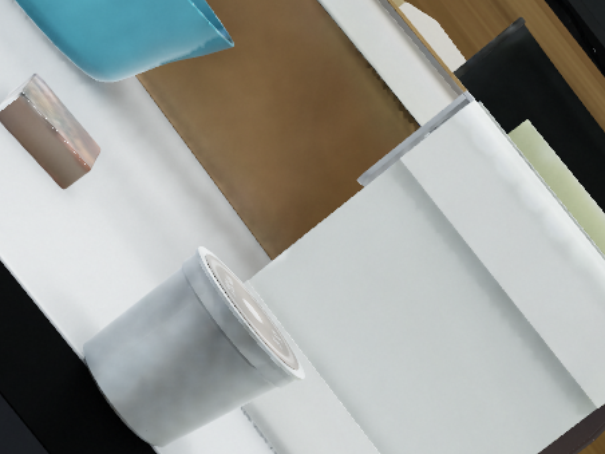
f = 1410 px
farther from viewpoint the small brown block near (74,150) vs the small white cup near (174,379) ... the small brown block
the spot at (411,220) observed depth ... 0.52 m
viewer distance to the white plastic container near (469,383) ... 0.51 m
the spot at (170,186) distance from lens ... 0.73 m
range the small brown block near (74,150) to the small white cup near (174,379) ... 0.15 m
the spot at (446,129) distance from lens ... 0.51 m
